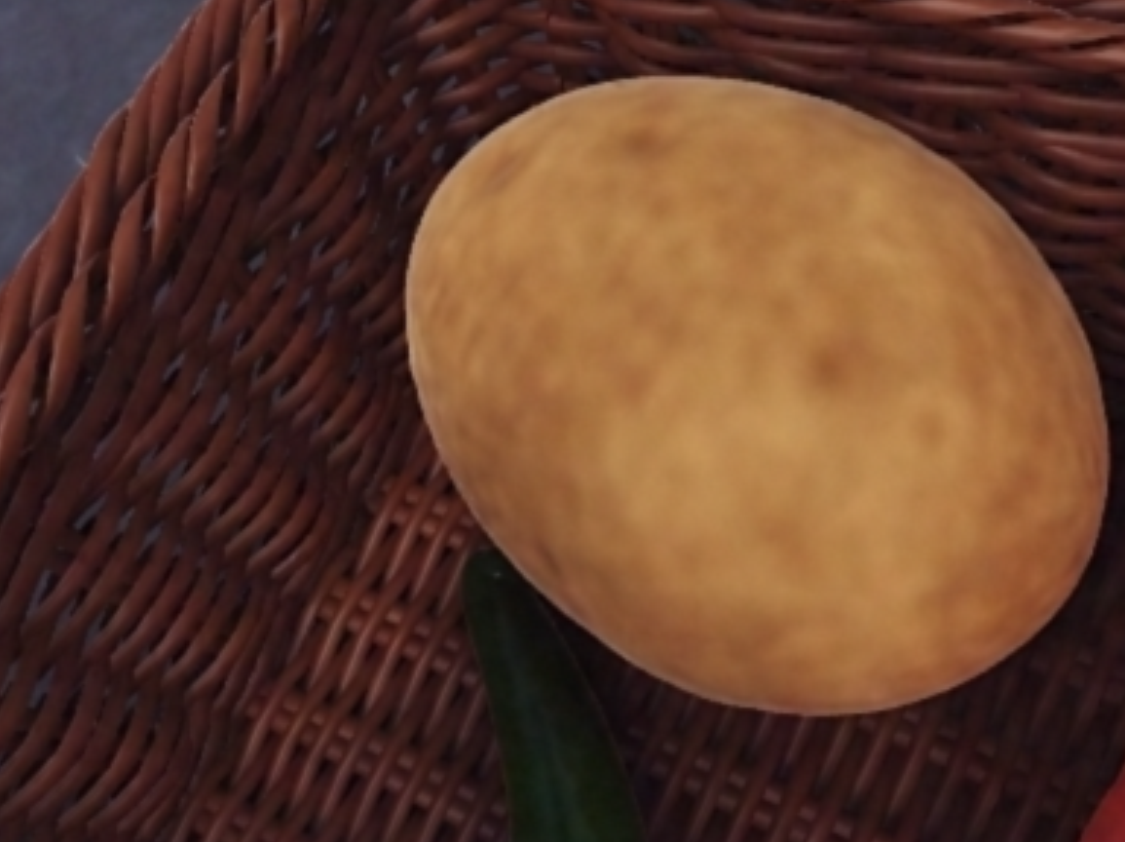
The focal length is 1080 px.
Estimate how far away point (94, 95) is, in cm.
22.7
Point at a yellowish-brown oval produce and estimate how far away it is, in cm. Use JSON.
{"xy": [653, 334], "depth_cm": 10.5}
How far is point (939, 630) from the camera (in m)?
0.107
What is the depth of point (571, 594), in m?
0.119
